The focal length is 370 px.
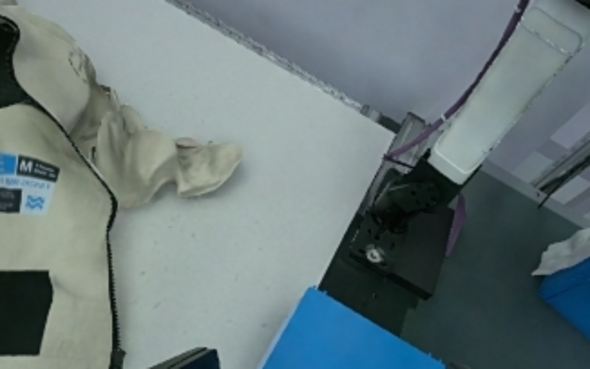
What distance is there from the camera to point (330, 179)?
0.621m

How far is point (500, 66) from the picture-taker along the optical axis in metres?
0.359

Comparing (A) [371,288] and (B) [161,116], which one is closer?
(A) [371,288]

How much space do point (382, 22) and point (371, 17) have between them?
22 millimetres

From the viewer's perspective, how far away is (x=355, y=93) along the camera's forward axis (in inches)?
32.77

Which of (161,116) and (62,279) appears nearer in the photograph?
(62,279)

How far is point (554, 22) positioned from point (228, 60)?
1.799ft

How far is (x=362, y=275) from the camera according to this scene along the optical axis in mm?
513

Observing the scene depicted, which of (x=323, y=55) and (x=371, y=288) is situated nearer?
(x=371, y=288)

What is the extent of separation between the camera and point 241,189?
1.856 ft

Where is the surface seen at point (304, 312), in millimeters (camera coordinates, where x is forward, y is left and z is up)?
(347, -11, -127)

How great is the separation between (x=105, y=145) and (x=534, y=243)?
712 mm

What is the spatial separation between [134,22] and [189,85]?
0.554 ft

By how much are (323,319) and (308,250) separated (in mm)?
182

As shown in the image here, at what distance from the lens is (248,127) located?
0.650 m

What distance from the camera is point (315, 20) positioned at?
30.74 inches

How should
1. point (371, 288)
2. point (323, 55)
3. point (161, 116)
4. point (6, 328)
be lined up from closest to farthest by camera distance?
point (6, 328)
point (371, 288)
point (161, 116)
point (323, 55)

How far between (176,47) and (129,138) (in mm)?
244

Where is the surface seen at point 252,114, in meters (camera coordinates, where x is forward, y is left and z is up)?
(0.671, 0.066, 0.108)

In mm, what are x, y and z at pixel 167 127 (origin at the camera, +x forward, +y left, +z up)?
(606, 188, 76)

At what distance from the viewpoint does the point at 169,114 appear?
623 mm

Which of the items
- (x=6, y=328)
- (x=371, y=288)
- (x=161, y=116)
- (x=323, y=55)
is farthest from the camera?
(x=323, y=55)

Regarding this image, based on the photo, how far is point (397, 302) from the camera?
497 millimetres
